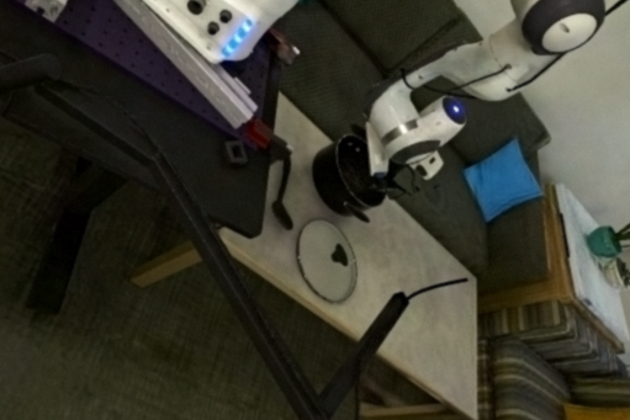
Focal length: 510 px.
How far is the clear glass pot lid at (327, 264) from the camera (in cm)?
137.0
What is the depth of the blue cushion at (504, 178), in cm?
211.8
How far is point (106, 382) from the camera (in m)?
1.318
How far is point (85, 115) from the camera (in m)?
0.555
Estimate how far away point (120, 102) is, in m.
0.704
